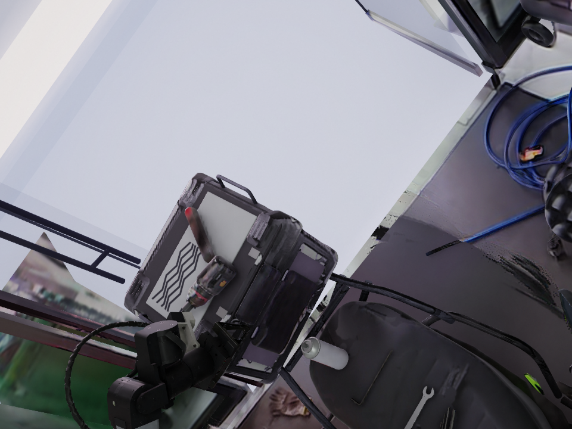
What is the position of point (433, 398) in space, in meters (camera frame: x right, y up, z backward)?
(0.336, -0.420, -1.442)

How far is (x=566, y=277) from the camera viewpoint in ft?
7.088

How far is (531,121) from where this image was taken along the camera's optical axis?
2.494 m

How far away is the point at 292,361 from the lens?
173.7 cm

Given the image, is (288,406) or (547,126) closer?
(547,126)

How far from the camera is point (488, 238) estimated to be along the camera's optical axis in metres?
2.414

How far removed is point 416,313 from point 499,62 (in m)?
1.114

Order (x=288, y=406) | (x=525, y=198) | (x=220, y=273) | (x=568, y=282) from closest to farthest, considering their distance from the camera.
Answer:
(x=220, y=273) → (x=568, y=282) → (x=525, y=198) → (x=288, y=406)

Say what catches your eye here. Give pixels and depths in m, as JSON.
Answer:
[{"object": "black motorcycle", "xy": [553, 411], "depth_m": 1.557}, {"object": "spray can", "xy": [323, 351], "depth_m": 1.500}, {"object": "drill", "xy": [210, 276], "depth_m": 1.438}]

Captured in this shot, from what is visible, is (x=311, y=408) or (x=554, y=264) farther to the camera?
(x=554, y=264)

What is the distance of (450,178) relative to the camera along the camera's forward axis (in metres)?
2.639

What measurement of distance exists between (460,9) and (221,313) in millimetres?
1609

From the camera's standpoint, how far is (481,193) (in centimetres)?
251.4

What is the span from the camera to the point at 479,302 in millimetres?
2333

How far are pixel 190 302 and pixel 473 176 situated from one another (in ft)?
4.989

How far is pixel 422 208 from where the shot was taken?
266.8 centimetres

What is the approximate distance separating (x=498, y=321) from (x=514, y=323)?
0.196 ft

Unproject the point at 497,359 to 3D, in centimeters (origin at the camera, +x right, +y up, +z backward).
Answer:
(73.7, -50.7, -220.3)
